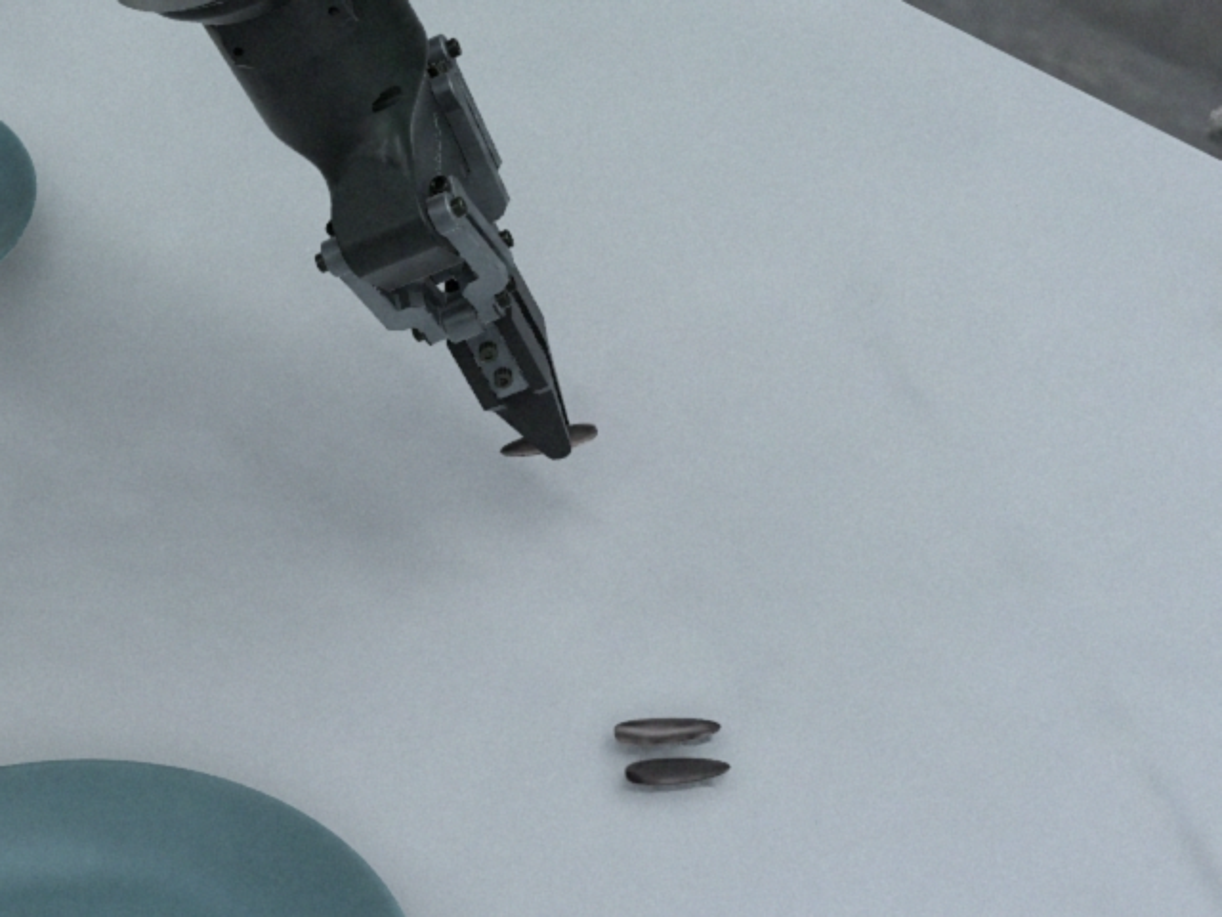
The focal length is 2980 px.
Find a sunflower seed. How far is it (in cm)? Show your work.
Location: (684, 728)
Endpoints: (614, 732), (716, 732)
Size in pixels = 716 - 614 = 102 px
Real size ≈ 2.8 cm
Distance = focal length · real size / size in pixels = 2980 · 2.8 / 102 = 81.8 cm
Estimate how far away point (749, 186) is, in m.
1.051
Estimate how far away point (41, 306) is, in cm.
98.5
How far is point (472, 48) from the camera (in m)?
1.128
